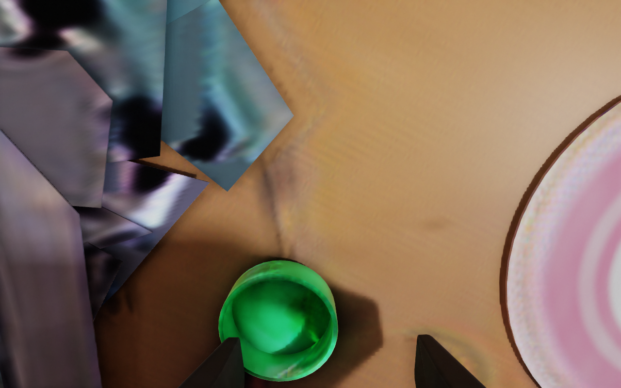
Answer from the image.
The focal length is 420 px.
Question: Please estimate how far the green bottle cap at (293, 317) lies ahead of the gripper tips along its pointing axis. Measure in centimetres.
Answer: That'd be 1.1 cm.

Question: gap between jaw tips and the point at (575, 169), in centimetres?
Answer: 7.6 cm in a straight line.

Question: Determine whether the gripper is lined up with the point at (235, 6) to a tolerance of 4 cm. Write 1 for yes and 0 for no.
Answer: 0

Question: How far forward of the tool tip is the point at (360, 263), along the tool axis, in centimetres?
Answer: About 1.6 cm, forward only.

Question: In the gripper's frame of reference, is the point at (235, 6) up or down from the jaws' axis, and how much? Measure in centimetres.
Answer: Go 7.9 cm up.

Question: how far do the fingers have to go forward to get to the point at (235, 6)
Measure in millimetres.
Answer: 28 mm from the fingertips.

